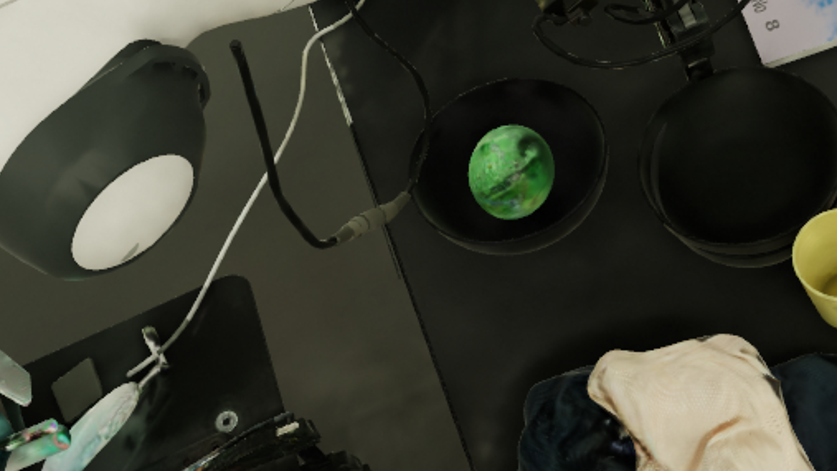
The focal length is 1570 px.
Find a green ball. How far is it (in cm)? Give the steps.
Position in the image: (519, 185)
Edge pixels: (511, 125), (511, 219)
Span in pixels = 219 - 125 = 94 px
Actual span ≈ 7.9 cm
Distance from the camera = focal length * actual span / span in pixels = 1570 * 7.9 / 94 = 131.9 cm
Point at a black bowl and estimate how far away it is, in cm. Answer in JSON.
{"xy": [747, 124], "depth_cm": 133.5}
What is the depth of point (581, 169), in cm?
136.6
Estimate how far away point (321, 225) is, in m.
2.275
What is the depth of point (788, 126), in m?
1.323
